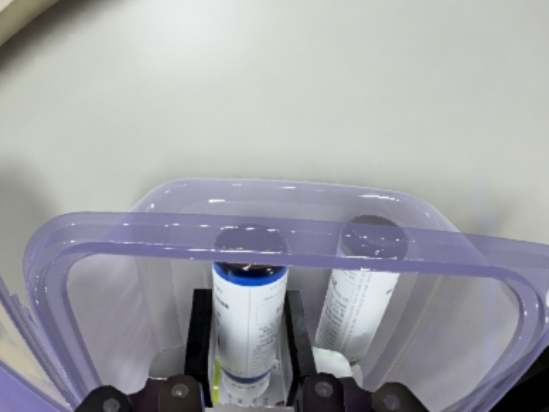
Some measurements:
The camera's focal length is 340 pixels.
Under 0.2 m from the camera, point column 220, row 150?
yes

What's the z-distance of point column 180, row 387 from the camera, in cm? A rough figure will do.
8 cm

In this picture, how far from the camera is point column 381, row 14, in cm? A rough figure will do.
9 cm

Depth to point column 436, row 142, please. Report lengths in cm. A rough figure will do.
11 cm

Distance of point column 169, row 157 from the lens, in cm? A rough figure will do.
11 cm

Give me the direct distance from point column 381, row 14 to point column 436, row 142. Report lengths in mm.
46 mm

